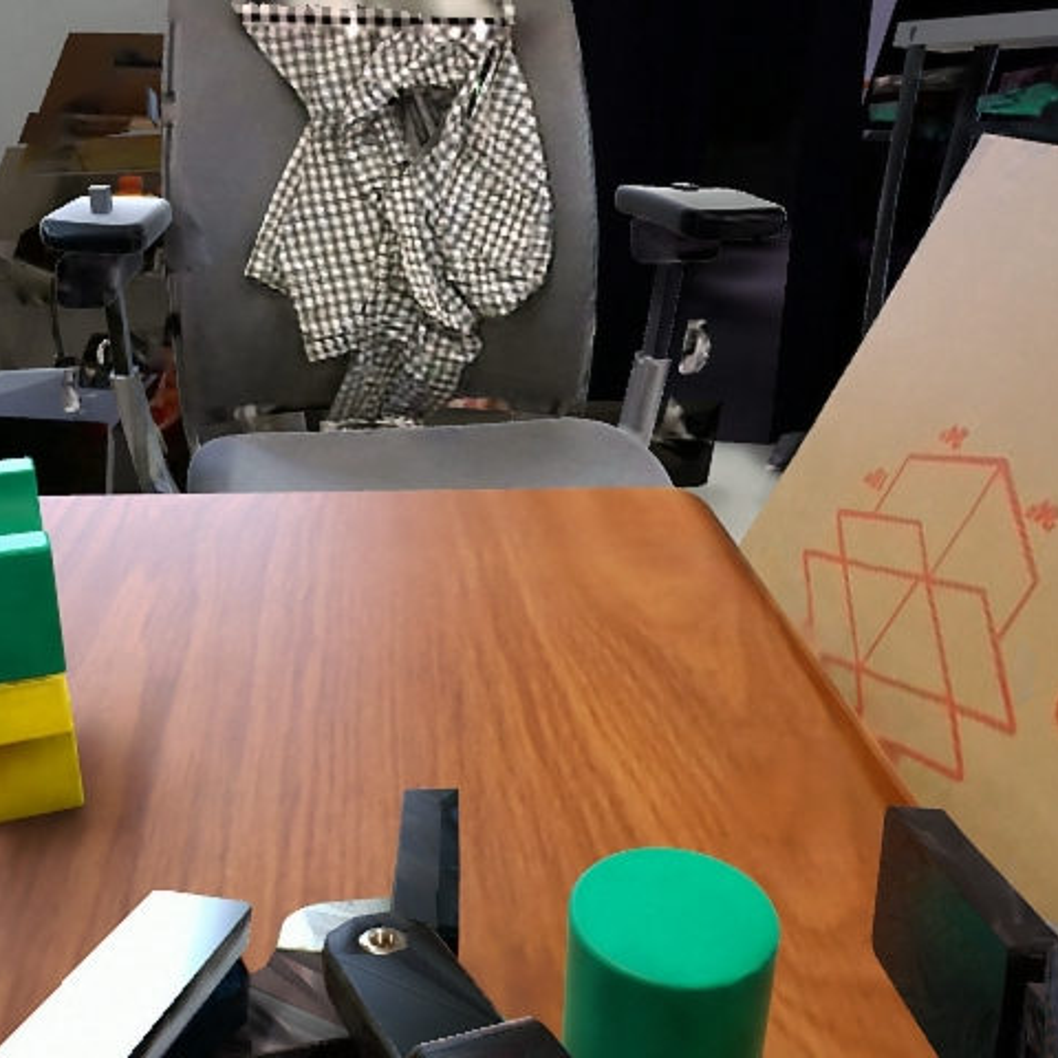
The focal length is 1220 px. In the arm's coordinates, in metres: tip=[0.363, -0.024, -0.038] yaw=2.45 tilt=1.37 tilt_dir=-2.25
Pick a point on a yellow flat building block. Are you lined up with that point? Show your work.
Yellow flat building block: at (27, 719)
Where the gripper would land if it went straight down: (655, 905)
Error right in the image ≈ -0.122 m
Error up in the image ≈ 0.088 m
Image right, in the arm's axes = (cos(yaw), sin(yaw)) = (cos(2.45), sin(2.45)) = (-0.770, 0.638)
Image up, in the arm's axes = (-sin(yaw), cos(yaw)) = (-0.638, -0.770)
Move = error right * image right + error up * image up = -0.122 * (-0.770, 0.638) + 0.088 * (-0.638, -0.770) = (0.038, -0.146) m
New position = tip + move = (0.363, -0.024) + (0.038, -0.146) = (0.401, -0.170) m
Length of the move = sqrt(0.038^2 + (-0.146)^2) = 0.151 m
Lined up (within 0.02 m)? 0.151 >= 0.02, so no
